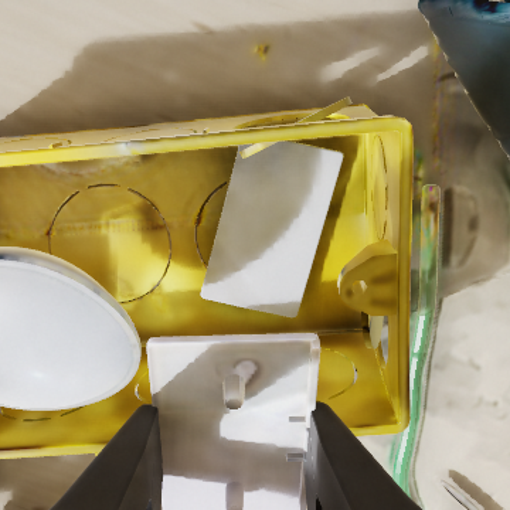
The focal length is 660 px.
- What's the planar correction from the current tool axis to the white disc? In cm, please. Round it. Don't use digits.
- left four centimetres and up one centimetre
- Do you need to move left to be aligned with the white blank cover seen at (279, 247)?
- no
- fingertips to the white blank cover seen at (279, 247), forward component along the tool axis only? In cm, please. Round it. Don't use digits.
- six centimetres
